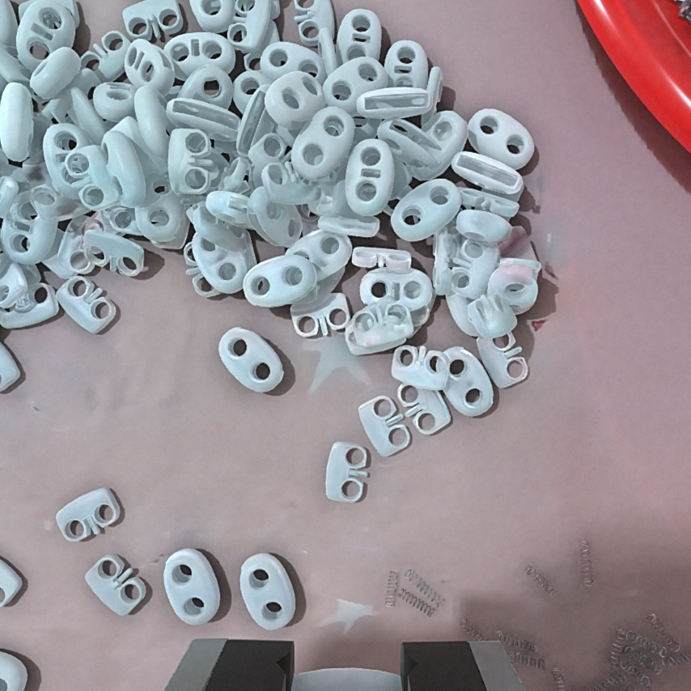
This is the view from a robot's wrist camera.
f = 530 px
The estimated depth of the surface at (368, 231) from the camera is 153 millimetres.
The distance from the white insert at (383, 689) to the surface at (368, 231) is 113 millimetres.
The white insert at (383, 689) sits 77 millimetres from the camera.
Along the camera's viewing axis, the surface at (635, 368) is 161 millimetres out.
The surface at (537, 159) sits 165 millimetres from the camera.
Relative to the camera, the surface at (140, 426) sits at a depth of 167 millimetres.
